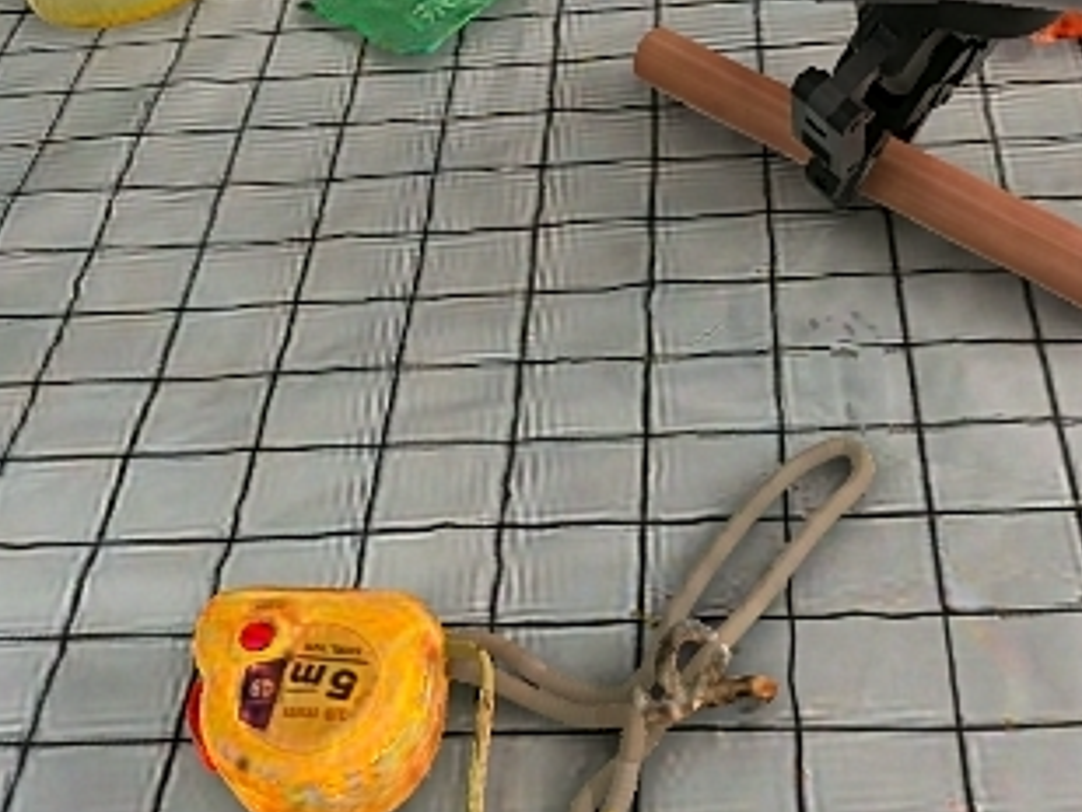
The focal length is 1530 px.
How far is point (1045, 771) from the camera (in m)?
0.434
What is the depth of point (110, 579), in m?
0.519
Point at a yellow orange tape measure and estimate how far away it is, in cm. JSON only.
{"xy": [355, 666], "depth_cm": 44.0}
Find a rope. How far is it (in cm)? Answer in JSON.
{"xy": [677, 698], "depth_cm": 44.4}
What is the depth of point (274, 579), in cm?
51.2
